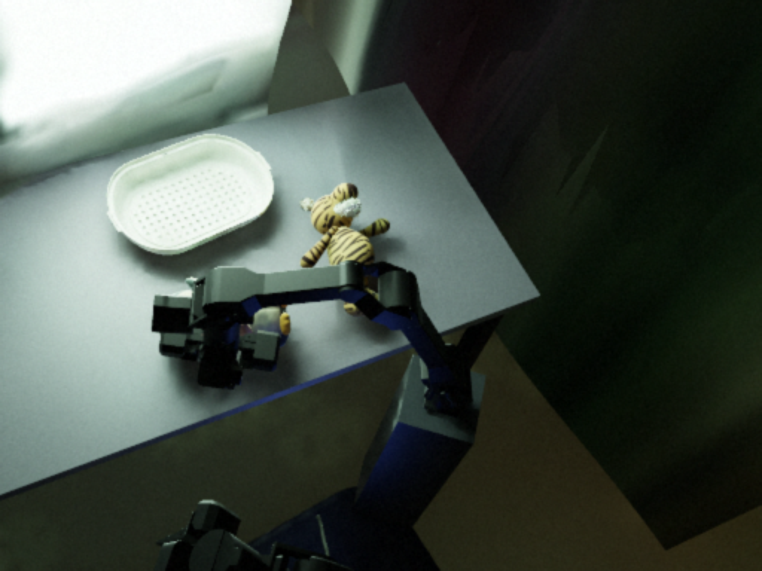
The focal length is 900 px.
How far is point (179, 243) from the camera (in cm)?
168.0
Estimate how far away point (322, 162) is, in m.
1.849
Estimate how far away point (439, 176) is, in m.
1.890
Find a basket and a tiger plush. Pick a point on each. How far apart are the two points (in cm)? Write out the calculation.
Basket: at (151, 213), depth ≈ 170.3 cm
Tiger plush: at (335, 211), depth ≈ 168.9 cm
Gap across the image ≈ 35.0 cm
Depth gap = 170.3 - 168.9 = 1.4 cm
Straight-line distance = √(gap across the image² + depth gap²) = √(35.0² + 1.4²) = 35.0 cm
